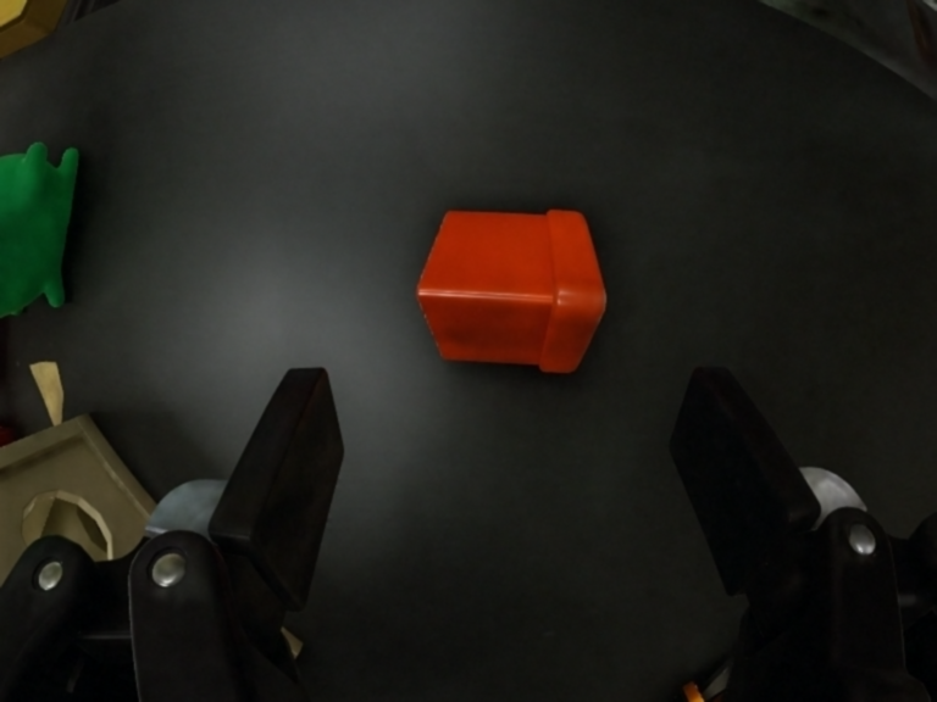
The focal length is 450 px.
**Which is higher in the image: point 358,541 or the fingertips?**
the fingertips

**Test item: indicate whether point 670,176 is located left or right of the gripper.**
right

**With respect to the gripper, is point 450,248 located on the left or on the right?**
left

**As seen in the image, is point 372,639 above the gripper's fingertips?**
no

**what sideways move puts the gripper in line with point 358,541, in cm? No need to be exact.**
left: 5

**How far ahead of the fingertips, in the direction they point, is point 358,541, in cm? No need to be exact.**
2

